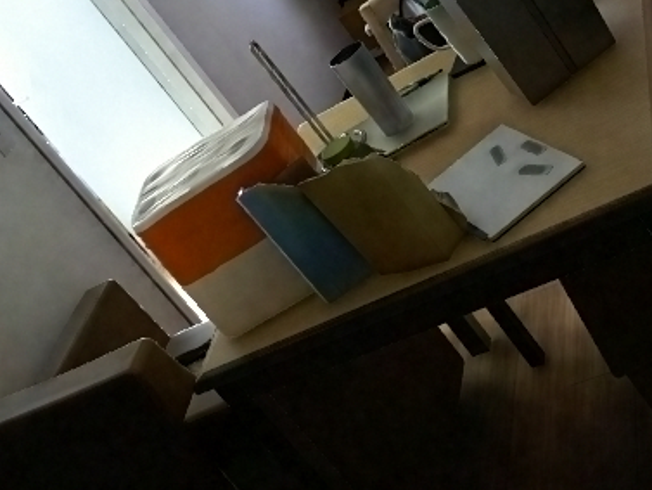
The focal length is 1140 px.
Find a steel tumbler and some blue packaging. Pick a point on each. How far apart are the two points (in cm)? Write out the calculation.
Steel tumbler: pixel (355, 77), depth: about 224.7 cm
Blue packaging: pixel (336, 264), depth: about 193.1 cm
Gap in the image plane: about 34.2 cm
Depth gap = 224.7 - 193.1 = 31.6 cm
Straight-line distance = sqrt(gap in the image plane^2 + depth gap^2) = sqrt(34.2^2 + 31.6^2) = 46.6 cm
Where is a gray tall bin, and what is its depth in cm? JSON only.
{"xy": [552, 38], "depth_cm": 201.6}
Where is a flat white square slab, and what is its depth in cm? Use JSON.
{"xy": [498, 187], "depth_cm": 187.2}
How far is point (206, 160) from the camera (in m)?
2.019
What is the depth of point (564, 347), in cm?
274.5
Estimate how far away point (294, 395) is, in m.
2.233
